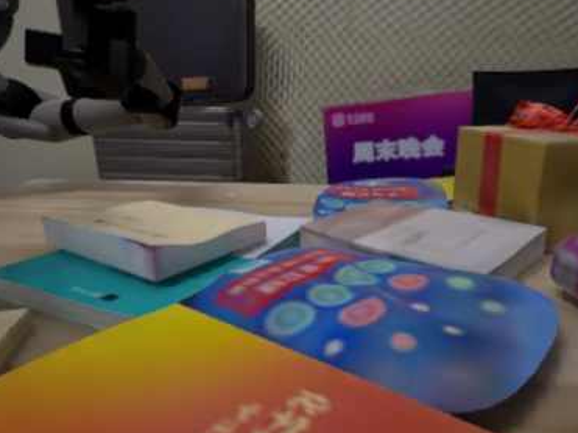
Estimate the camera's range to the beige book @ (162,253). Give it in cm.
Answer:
Roughly 36.9 cm.
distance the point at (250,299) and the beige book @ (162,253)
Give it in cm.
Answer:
Looks like 9.0 cm.
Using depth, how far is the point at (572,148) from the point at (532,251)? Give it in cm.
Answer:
It comes to 11.5 cm.
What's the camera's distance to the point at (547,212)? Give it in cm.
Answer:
45.5 cm, roughly.
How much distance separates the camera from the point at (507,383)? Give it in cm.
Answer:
It's about 22.9 cm away.
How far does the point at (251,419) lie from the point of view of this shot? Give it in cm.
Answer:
20.5 cm, roughly.
